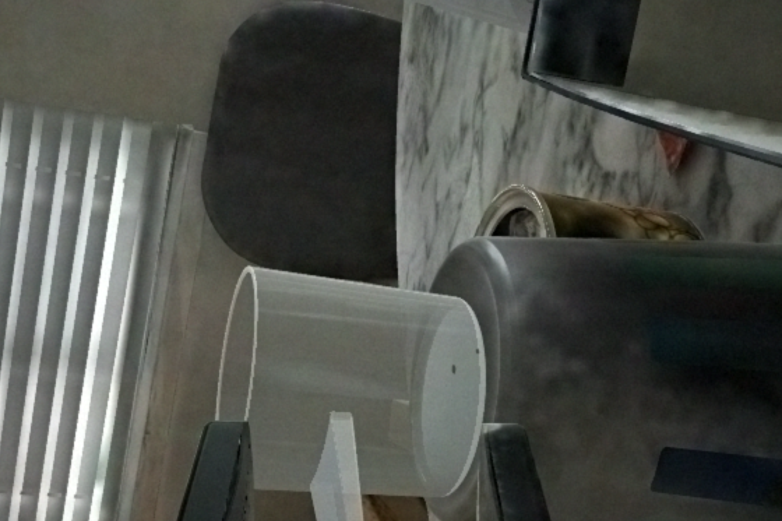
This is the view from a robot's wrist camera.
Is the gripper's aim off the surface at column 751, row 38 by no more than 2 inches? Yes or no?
No
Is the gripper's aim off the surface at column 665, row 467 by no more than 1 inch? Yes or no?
No
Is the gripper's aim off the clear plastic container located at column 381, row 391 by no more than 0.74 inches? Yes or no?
Yes
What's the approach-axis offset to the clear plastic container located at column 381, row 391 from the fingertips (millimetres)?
Along where the gripper points, the separation between its tips and the clear plastic container located at column 381, row 391 is 35 millimetres.
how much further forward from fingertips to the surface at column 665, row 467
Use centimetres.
In the gripper's forward direction, the gap from the tips to the surface at column 665, row 467 measures 3.3 centimetres.
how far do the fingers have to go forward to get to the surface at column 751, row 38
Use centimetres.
The forward distance from the fingertips along the approach axis to the surface at column 751, row 38 is 9.9 centimetres.
